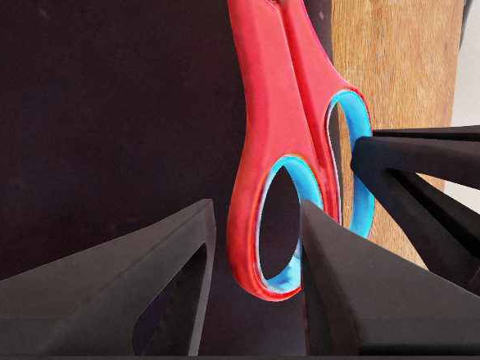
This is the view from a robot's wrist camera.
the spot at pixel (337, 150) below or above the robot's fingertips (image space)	above
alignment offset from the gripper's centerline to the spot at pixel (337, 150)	right: 0.039 m, down: 0.024 m
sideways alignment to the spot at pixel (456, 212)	right: 0.076 m
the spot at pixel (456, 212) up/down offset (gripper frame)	down: 0.015 m
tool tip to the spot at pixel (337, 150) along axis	0.099 m
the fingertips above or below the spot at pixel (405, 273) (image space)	above
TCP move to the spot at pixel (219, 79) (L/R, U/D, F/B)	left: 0.017 m, up: 0.029 m, forward: 0.052 m
